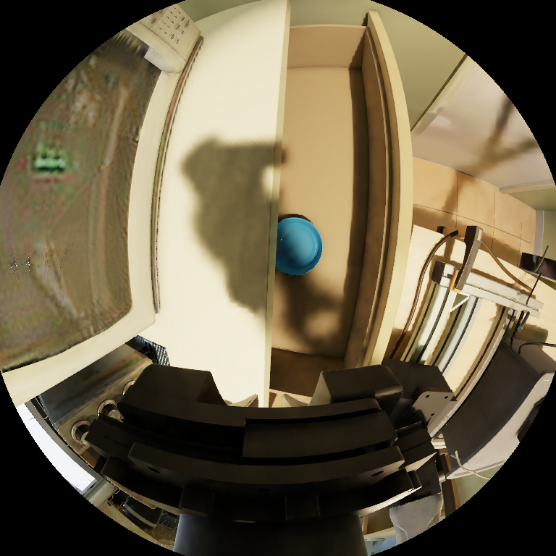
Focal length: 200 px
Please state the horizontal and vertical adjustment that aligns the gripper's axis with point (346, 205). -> 15.7 cm right / 16.3 cm up
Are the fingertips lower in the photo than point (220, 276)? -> yes
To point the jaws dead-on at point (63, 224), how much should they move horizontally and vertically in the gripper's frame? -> 19.5 cm left / 14.7 cm up
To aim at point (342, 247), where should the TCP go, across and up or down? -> 15.1 cm right / 7.2 cm up
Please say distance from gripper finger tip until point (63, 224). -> 24.5 cm
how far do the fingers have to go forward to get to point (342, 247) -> 30.2 cm
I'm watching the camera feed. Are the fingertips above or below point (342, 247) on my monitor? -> below
